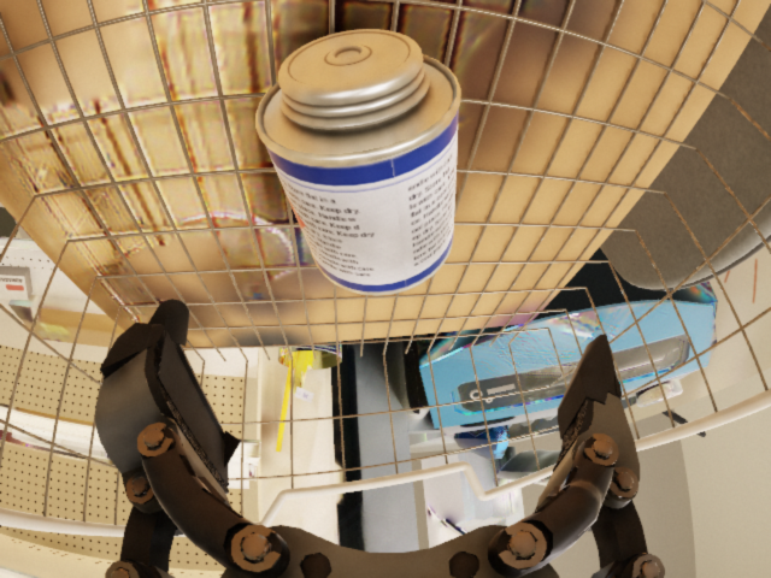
Prompt: Which is closer to the end-of-arm tool, the cardboard box seen at (240, 39) or the spot at (657, 96)?
Response: the cardboard box seen at (240, 39)

Prompt: Work out how far left or right the spot at (339, 233) is from the claw.
Response: 0.7 in to the left

Prompt: Where along the depth axis is the spot at (339, 233), counting from the camera?
Response: around 5.2 in

Prompt: Operator check: the spot at (551, 23) left or right of TCP?
Response: right

Prompt: How far is the spot at (551, 23) from where the picture was taken?
Response: around 4.9 in

